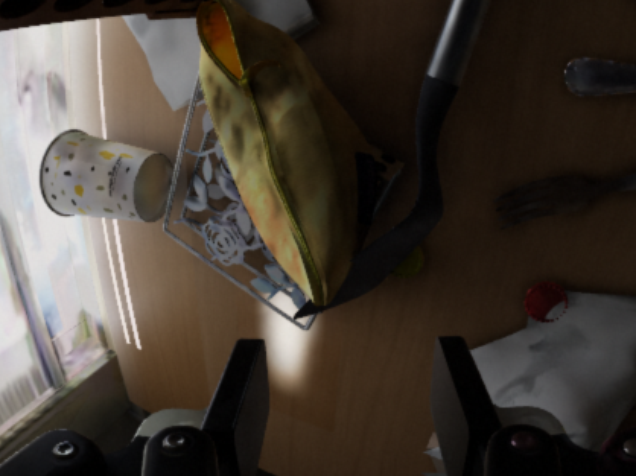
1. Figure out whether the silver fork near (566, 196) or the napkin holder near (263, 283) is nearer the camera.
silver fork
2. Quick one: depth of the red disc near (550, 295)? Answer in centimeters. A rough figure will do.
32
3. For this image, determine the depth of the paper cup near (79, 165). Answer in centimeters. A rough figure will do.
39
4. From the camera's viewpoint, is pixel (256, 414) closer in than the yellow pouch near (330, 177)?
yes
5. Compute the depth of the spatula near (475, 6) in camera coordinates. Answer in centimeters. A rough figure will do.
24
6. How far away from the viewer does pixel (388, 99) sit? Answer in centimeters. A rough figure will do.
32
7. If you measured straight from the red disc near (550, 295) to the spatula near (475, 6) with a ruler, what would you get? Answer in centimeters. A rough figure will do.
20
